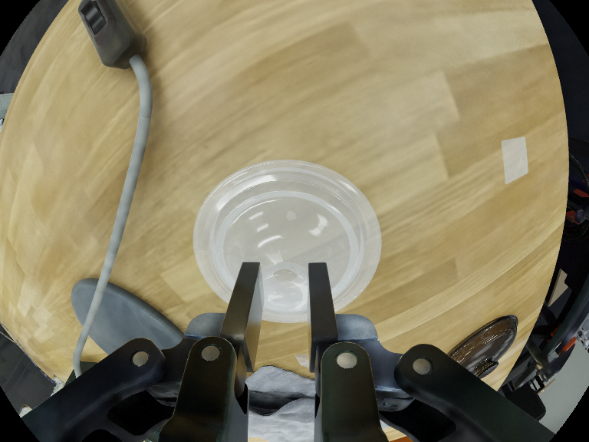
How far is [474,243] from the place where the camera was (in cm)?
12.1

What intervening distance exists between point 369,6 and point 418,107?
0.176 ft

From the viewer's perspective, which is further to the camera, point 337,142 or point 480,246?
point 480,246

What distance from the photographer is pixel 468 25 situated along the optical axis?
0.218 feet

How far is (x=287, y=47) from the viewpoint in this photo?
8.0 centimetres

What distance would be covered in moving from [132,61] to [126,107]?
0.98 inches

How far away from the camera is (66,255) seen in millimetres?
127

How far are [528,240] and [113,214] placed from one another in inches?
11.95

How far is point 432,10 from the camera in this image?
2.61 inches

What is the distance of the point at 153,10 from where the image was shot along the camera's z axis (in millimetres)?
66

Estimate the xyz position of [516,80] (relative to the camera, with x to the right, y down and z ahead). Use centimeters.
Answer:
(13.5, -8.5, 7.5)

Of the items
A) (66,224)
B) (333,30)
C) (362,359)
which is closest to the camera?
(362,359)

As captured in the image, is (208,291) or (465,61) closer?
(465,61)

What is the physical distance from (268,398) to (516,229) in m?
0.271

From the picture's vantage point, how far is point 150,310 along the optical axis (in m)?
0.138

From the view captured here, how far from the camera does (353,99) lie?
0.294 feet

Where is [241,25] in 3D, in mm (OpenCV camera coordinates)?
(-23, -85, 75)
